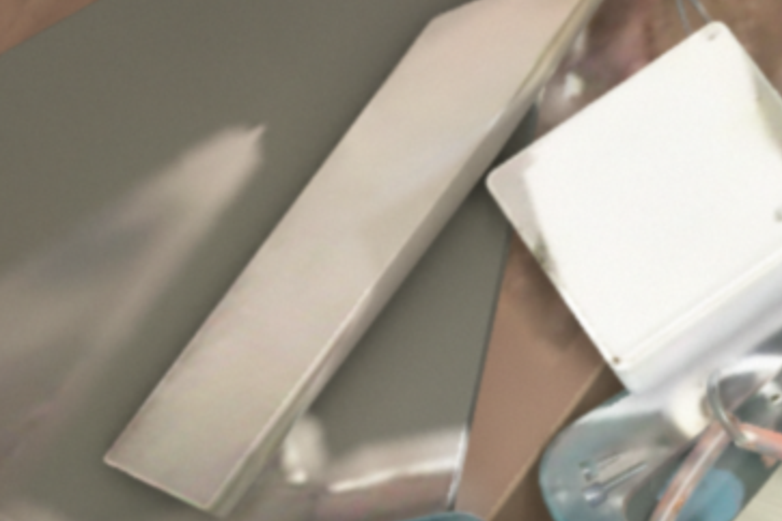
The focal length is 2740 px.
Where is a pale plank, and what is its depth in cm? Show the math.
Location: (414, 156)
Edges: (308, 184), (415, 264)
Apparent size = √((415 - 308)² + (264 - 184)²) = 134 px
True size ≈ 5.3 cm
Depth = focal length · true size / apparent size = 2740 · 5.3 / 134 = 108.4 cm
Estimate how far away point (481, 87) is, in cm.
109.1
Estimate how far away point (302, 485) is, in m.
1.101
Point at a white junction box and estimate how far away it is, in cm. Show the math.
Location: (724, 218)
Edges: (608, 92), (761, 314)
Apparent size = √((761 - 608)² + (314 - 92)²) = 270 px
True size ≈ 10.3 cm
Depth = focal length · true size / apparent size = 2740 · 10.3 / 270 = 104.5 cm
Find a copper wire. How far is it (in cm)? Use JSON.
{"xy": [673, 504], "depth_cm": 104.1}
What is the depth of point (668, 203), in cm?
103.0
